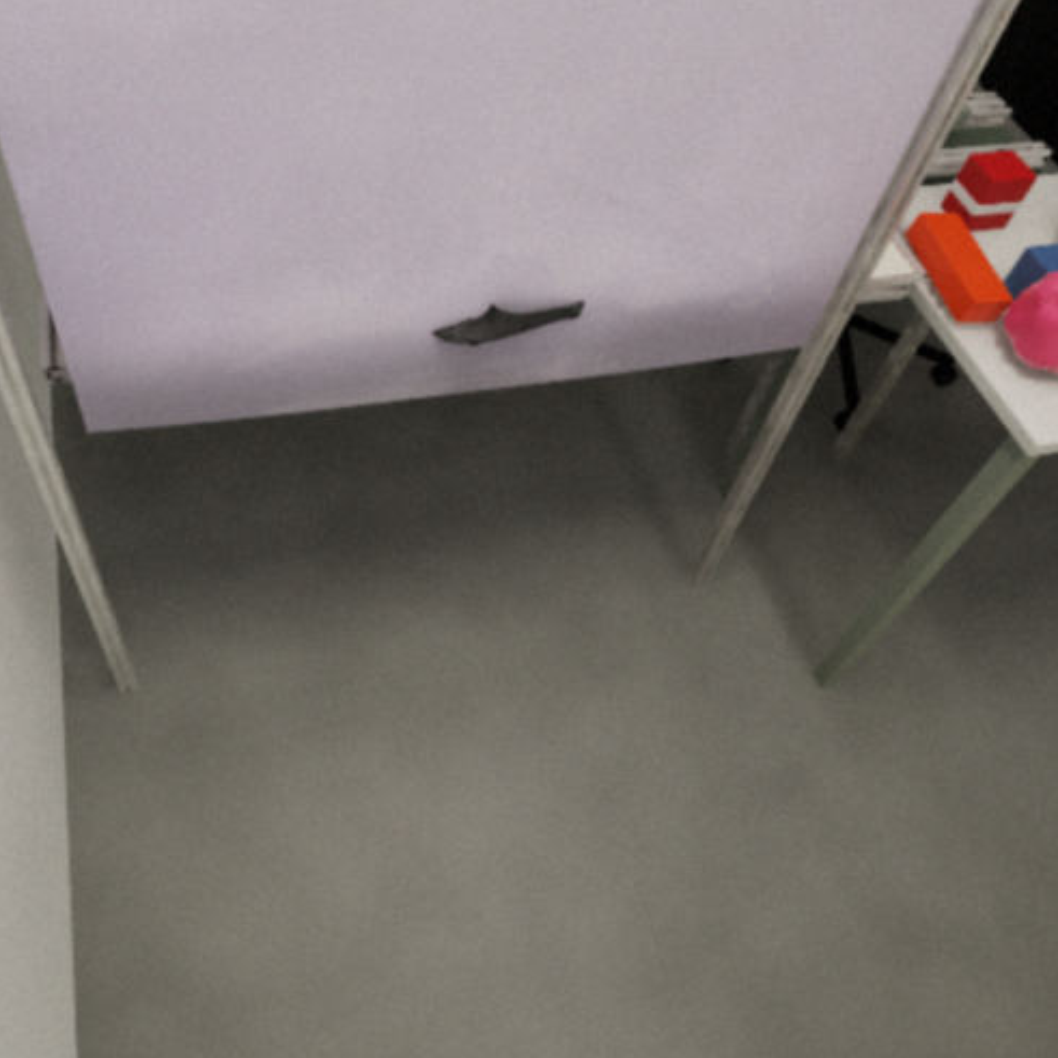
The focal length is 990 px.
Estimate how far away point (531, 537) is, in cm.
207.9
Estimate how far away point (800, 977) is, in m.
1.61
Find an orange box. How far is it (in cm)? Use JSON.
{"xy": [975, 276], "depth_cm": 141.1}
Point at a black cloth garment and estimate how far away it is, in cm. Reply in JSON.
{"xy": [490, 330], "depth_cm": 129.8}
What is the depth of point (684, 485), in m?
2.20
